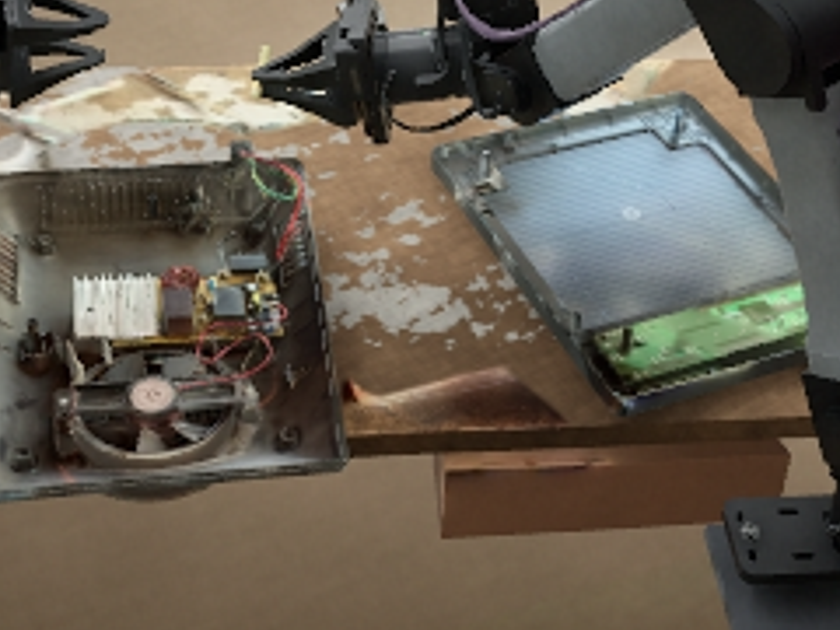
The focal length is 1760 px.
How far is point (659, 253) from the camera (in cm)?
151.6
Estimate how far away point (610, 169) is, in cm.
161.0
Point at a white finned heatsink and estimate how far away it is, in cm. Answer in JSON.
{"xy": [117, 320], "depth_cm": 136.9}
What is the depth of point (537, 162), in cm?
161.2
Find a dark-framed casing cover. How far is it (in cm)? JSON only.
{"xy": [701, 253], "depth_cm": 151.9}
